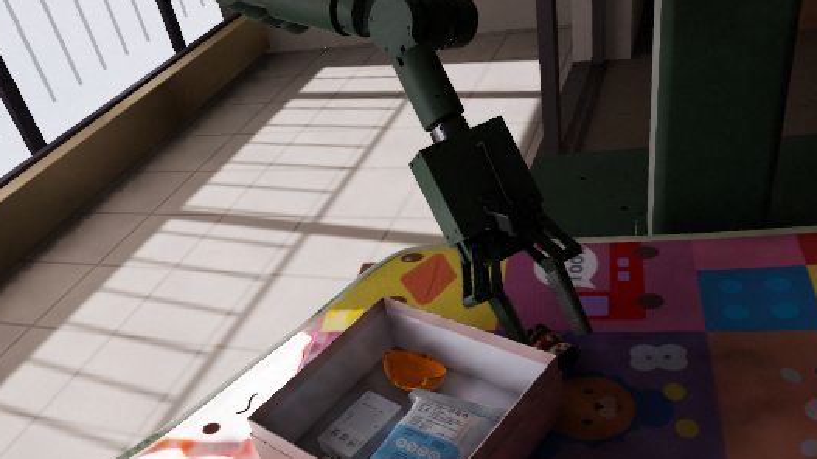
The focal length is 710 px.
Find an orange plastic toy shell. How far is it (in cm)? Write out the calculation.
Location: (410, 366)
Opposite edges: (383, 368), (445, 373)
Size in pixels = √((445 - 383)² + (373 - 368)²) = 62 px
Real size ≈ 6.2 cm
Distance from the camera = focal length · real size / size in pixels = 710 · 6.2 / 62 = 71.0 cm
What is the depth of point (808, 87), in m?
2.049
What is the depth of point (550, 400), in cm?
61.1
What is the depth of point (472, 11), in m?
0.735
